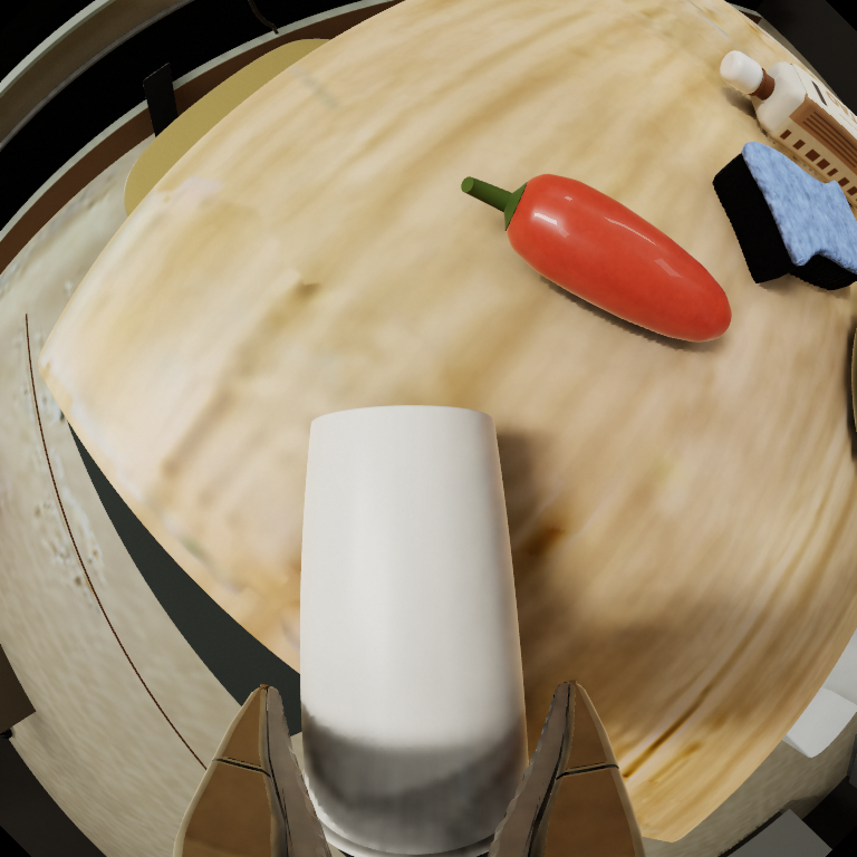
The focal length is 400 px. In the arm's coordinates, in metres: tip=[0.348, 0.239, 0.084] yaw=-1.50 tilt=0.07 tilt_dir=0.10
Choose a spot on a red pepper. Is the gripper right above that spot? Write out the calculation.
Red pepper: at (609, 261)
Spot straight below the gripper: (419, 654)
Offset right in the picture ≈ 0.072 m
Offset up in the picture ≈ 0.160 m
Picture right, in the arm's axes = (cos(yaw), sin(yaw)) = (cos(-1.50), sin(-1.50)) = (0.071, -0.997)
Picture up, in the arm's axes = (-sin(yaw), cos(yaw)) = (0.997, 0.071)
Move = offset right × picture right + offset up × picture up = 0.072 × (0.071, -0.997) + 0.160 × (0.997, 0.071) = (0.165, -0.060) m
New position = tip + move = (0.348, 0.239) + (0.165, -0.060) = (0.513, 0.179) m
Distance to move = √(0.165² + (-0.060)²) = 0.176 m
Lined up (within 0.02 m)? 0.176 ≥ 0.02, so no
